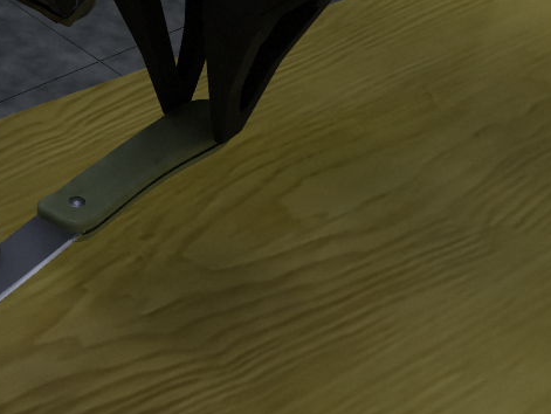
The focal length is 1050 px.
Camera-to-pixel (x=55, y=354) range?
Answer: Approximately 47.0 centimetres.
What's nearer the camera in this picture, pixel (x=365, y=378) or pixel (x=344, y=215)?
Answer: Pixel (x=365, y=378).
pixel (x=151, y=242) vs pixel (x=290, y=149), which is further away
Answer: Pixel (x=290, y=149).
depth of pixel (x=269, y=270)
Answer: Approximately 53.9 centimetres.
What's the camera's distance to pixel (x=56, y=401)?
Answer: Approximately 44.9 centimetres.
In the actual world, pixel (x=290, y=149) is how far from pixel (x=56, y=401)?
Answer: Approximately 23.7 centimetres.
